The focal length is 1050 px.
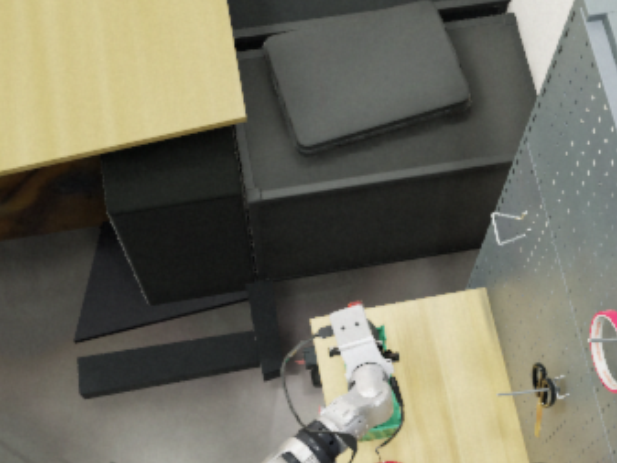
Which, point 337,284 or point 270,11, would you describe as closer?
point 270,11

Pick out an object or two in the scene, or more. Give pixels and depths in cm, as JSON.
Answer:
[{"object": "tape roll", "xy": [595, 321], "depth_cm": 110.5}, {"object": "flat case", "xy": [356, 72], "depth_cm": 196.3}]

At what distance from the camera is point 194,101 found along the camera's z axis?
185.8 centimetres

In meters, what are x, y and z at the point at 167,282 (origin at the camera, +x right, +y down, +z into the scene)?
(-0.296, 0.108, 2.211)

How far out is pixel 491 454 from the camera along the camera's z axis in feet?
5.29

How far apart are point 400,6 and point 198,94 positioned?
1.455 feet

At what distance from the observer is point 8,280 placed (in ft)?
7.77

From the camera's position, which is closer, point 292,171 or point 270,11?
point 292,171

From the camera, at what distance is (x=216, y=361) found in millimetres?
2246

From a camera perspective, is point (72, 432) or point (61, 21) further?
point (72, 432)

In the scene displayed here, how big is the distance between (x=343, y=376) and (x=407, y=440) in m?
0.14

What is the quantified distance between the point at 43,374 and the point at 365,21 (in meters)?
1.02

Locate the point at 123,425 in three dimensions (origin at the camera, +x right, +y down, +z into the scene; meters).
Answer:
(-0.394, 0.414, 2.238)

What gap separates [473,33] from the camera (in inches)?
80.94

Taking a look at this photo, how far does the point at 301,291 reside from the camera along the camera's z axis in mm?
2355

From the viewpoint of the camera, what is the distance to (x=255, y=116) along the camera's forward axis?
6.513ft

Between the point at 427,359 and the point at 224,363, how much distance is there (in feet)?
2.25

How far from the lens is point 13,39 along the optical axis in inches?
75.08
